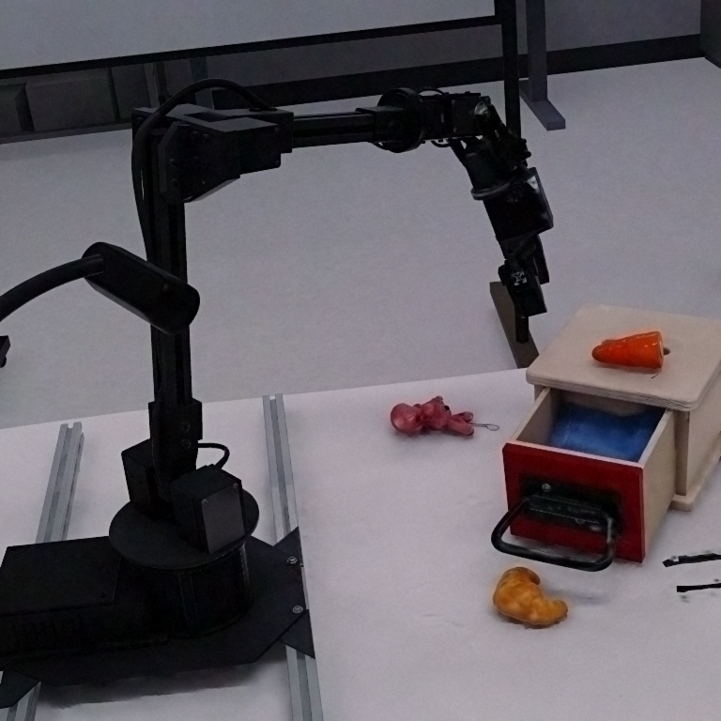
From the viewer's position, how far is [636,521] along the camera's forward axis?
3.110 feet

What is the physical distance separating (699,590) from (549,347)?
0.847 feet

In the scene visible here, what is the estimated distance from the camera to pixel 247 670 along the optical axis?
906 millimetres

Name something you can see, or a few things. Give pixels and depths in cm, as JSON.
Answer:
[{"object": "orange brown toy croissant", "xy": [525, 591], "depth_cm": 91.8}, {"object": "wooden drawer box", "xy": [631, 500], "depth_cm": 94.0}, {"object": "pink rabbit", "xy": [408, 418], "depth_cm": 116.5}]

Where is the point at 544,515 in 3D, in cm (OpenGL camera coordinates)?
(15.0, -12.7, -99.0)

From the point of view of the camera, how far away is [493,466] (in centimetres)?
112.7

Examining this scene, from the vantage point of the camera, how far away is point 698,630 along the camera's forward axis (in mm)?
897

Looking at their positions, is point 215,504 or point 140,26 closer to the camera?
point 215,504

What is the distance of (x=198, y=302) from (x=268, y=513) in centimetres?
47.5

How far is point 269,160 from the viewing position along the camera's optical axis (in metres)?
0.805

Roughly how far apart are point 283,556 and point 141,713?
0.580 feet

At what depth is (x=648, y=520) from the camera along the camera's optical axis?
3.173ft

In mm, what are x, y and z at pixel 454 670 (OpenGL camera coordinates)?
(69, -226, -884)

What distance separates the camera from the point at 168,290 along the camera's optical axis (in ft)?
2.084

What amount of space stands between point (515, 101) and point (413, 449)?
1528 mm

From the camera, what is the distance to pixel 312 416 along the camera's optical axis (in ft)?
4.087

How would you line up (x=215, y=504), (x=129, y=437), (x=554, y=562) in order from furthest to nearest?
(x=129, y=437) → (x=554, y=562) → (x=215, y=504)

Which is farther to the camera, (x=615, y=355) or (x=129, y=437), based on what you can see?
(x=129, y=437)
